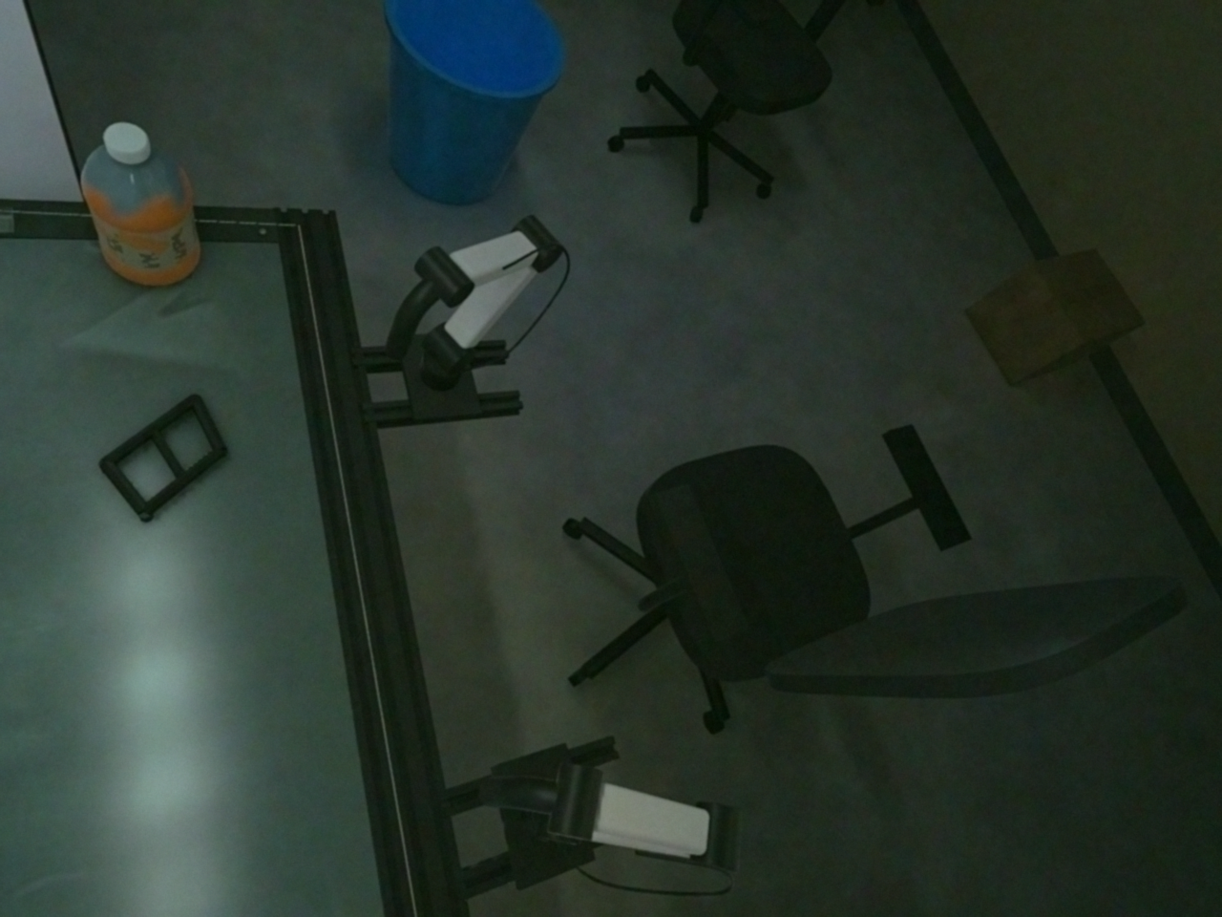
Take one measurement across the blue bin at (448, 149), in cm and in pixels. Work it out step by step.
Real size ≈ 41.6 cm
Opposite edges: (387, 103), (540, 103)
Apparent size = 540 - 387 = 153 px
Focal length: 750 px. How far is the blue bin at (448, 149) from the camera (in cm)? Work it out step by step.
Depth = focal length · real size / apparent size = 750 · 41.6 / 153 = 203.9 cm
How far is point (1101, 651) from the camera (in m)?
0.899
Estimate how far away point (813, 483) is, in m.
1.675
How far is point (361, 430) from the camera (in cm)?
102.8
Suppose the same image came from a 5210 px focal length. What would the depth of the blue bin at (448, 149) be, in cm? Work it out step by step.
Depth = focal length · real size / apparent size = 5210 · 41.6 / 153 = 1416.6 cm
